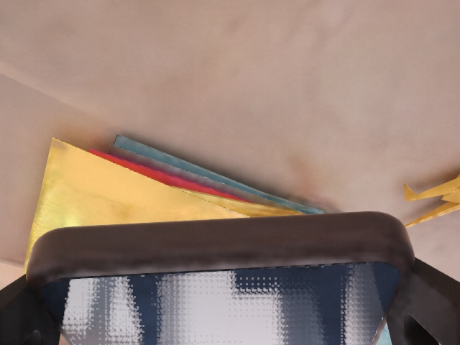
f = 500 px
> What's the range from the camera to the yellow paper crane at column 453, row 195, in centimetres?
26.7 centimetres.
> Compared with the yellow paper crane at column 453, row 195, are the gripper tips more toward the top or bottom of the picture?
Bottom.
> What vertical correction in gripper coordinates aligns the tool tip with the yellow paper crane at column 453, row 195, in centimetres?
Down 6.5 centimetres.
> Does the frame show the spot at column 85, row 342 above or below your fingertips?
Below.
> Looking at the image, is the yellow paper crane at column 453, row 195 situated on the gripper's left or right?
Right.
